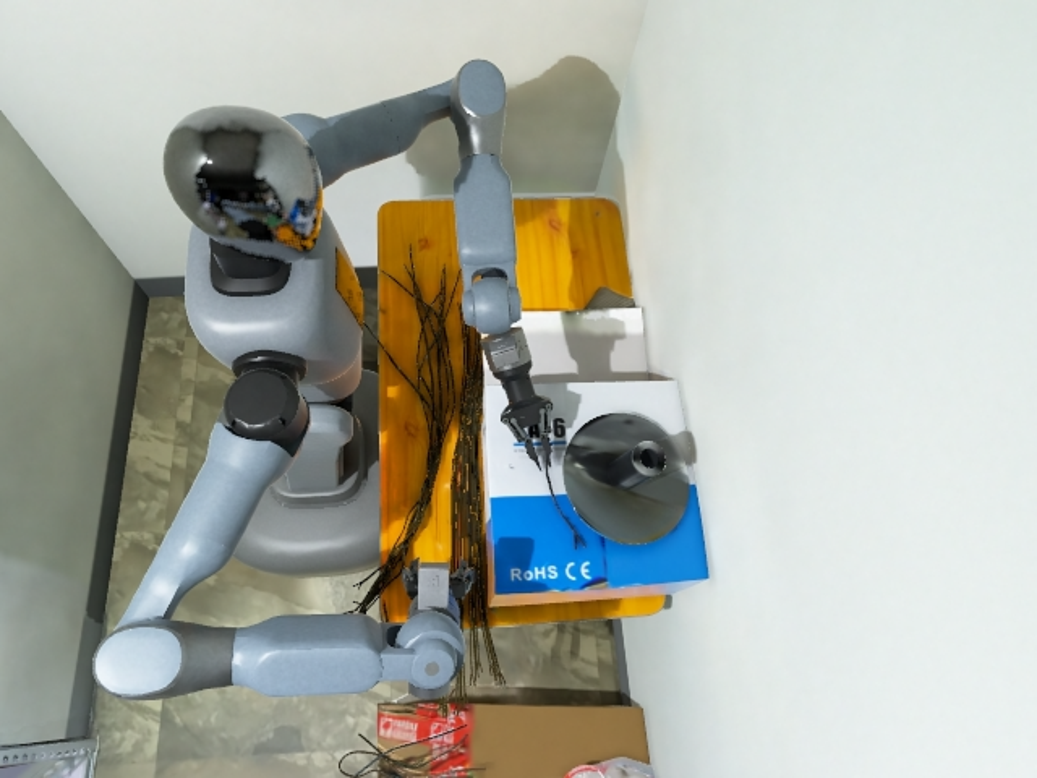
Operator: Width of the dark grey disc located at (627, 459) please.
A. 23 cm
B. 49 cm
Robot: A. 23 cm
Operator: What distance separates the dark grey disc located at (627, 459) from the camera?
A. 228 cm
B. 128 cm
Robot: B. 128 cm
